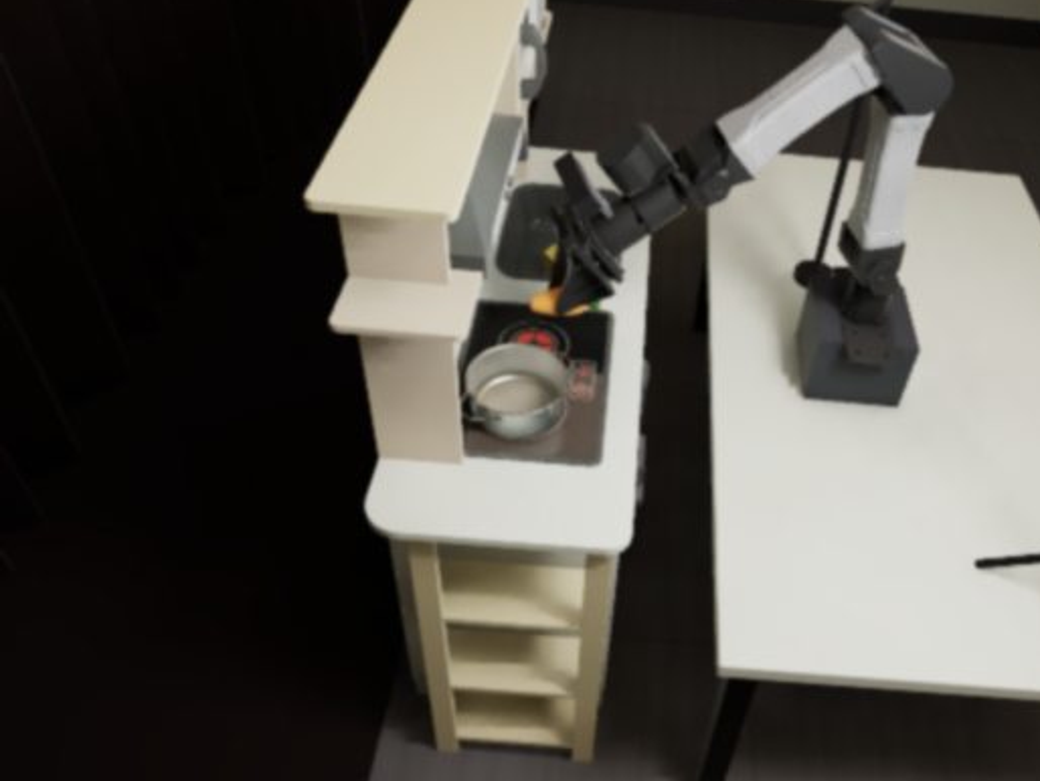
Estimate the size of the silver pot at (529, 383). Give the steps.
Actual size ≈ 11.9 cm
Opposite edges: (465, 377), (562, 401)
Size in the image = √((562 − 465)² + (401 − 377)²) = 100 px
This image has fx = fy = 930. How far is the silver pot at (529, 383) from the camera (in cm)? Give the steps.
Distance = focal length × actual size ÷ size in the image = 930 × 11.9 ÷ 100 = 110.7 cm
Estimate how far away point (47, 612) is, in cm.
147.4
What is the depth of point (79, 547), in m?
1.564
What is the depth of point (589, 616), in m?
1.112
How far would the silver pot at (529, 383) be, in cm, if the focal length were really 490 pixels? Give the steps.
Distance = focal length × actual size ÷ size in the image = 490 × 11.9 ÷ 100 = 58.3 cm
